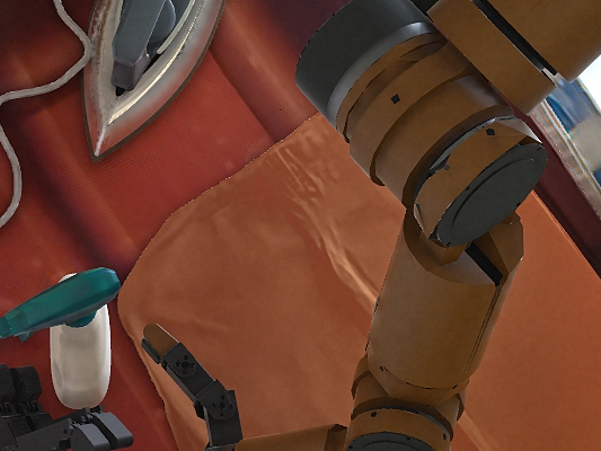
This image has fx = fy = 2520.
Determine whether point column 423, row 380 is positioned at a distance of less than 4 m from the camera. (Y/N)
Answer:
Y
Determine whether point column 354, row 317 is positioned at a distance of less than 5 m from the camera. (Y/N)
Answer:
Y
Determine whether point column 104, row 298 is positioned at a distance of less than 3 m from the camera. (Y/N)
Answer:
Y
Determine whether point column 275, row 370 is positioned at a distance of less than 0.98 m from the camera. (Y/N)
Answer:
N
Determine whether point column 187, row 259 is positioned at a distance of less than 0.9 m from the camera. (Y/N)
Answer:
N
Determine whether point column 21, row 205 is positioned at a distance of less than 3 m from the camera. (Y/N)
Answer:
Y
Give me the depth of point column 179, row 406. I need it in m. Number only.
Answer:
2.12
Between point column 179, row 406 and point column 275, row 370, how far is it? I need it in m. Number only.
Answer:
0.09
